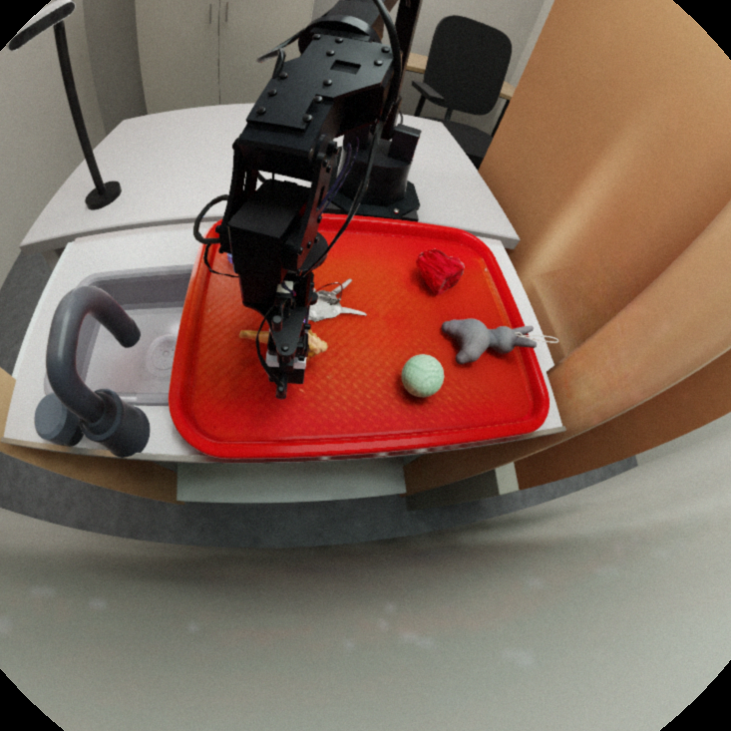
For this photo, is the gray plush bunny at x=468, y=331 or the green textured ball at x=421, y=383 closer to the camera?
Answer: The green textured ball is closest.
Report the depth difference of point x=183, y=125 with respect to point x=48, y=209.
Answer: 0.171 m behind.
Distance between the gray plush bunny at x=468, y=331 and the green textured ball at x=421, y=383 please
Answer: That's roughly 0.093 m.
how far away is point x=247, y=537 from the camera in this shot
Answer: The depth is 0.847 m.
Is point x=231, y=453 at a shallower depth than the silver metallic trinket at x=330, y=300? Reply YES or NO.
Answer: YES
